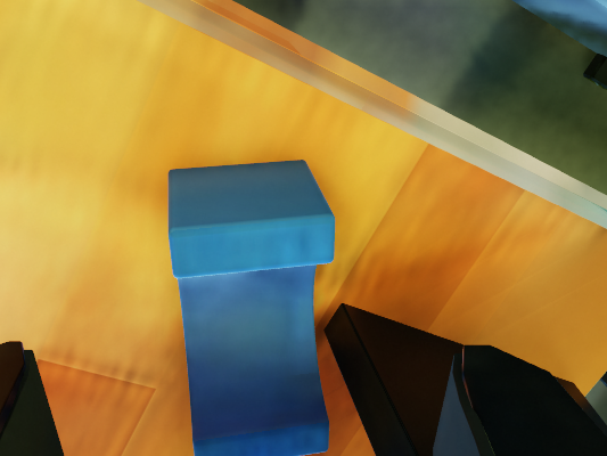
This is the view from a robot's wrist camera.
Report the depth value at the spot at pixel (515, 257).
15.8 cm.
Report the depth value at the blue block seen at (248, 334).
13.8 cm.
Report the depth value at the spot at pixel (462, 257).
15.5 cm.
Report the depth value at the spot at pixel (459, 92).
72.0 cm.
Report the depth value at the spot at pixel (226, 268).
10.9 cm.
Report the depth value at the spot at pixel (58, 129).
12.1 cm.
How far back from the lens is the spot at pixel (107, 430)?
15.9 cm.
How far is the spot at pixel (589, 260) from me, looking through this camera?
16.3 cm.
